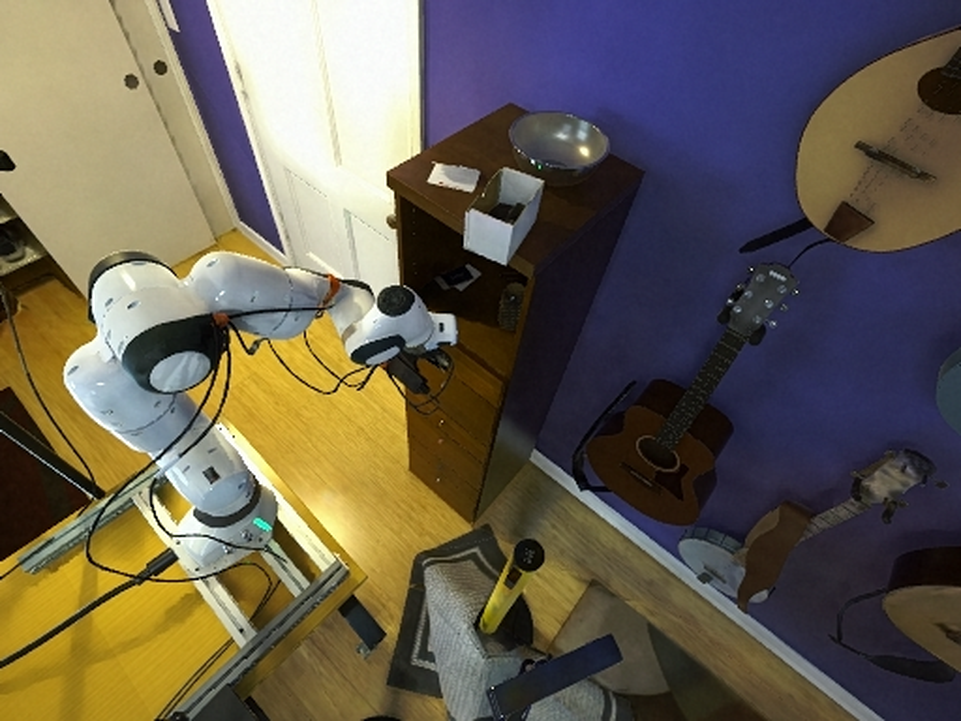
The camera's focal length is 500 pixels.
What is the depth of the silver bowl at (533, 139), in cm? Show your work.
Physical size ≈ 19.7 cm
Opposite edges: (512, 148), (610, 148)
Size in the image = 610 - 512 = 98 px
Distance from the camera = focal length * physical size / size in the image = 500 * 19.7 / 98 = 100.5 cm
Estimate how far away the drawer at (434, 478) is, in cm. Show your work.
Physical size ≈ 35.1 cm
Opposite edges: (409, 456), (474, 514)
Size in the image = sqrt((474 - 409)^2 + (514 - 456)^2) = 87 px
Distance from the camera = focal length * physical size / size in the image = 500 * 35.1 / 87 = 201.7 cm
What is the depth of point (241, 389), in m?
2.353
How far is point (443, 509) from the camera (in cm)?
210.2
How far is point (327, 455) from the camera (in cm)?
219.9
